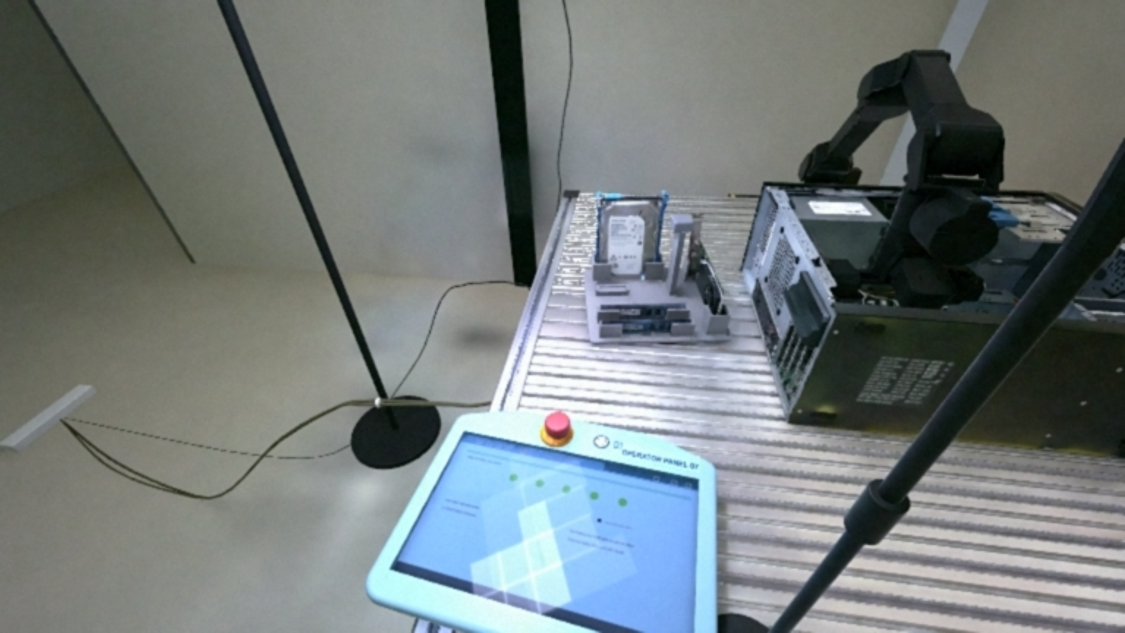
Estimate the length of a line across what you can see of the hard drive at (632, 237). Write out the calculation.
Physical size ≈ 14.2 cm
Edge pixels: (632, 196), (632, 275)
Size in pixels = 275 - 196 = 79 px
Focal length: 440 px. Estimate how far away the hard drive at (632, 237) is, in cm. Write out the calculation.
Distance = focal length · physical size / size in pixels = 440 · 14.2 / 79 = 79.1 cm
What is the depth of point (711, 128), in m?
1.683
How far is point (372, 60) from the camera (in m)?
1.708
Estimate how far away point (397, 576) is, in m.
0.390
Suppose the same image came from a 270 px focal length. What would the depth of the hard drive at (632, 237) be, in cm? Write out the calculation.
Distance = focal length · physical size / size in pixels = 270 · 14.2 / 79 = 48.5 cm
